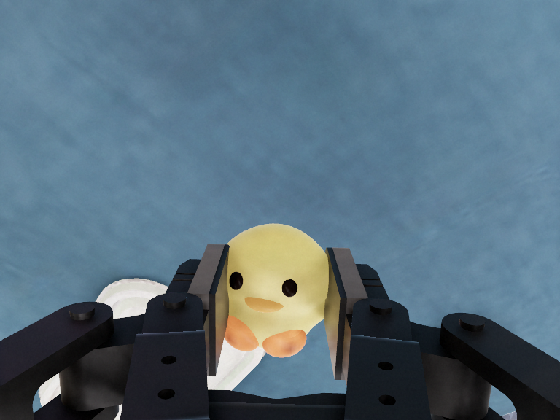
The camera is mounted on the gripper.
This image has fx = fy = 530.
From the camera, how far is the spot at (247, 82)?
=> Approximately 25.9 centimeters.
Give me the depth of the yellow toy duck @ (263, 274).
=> Approximately 14.4 centimeters.
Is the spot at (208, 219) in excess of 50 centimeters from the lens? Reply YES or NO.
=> NO.
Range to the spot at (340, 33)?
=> Approximately 24.4 centimeters.
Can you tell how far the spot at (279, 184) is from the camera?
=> Approximately 29.6 centimeters.
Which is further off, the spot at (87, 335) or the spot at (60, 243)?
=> The spot at (60, 243).
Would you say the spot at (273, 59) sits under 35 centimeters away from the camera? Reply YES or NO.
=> YES.
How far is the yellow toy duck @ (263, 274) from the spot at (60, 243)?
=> Approximately 22.4 centimeters.
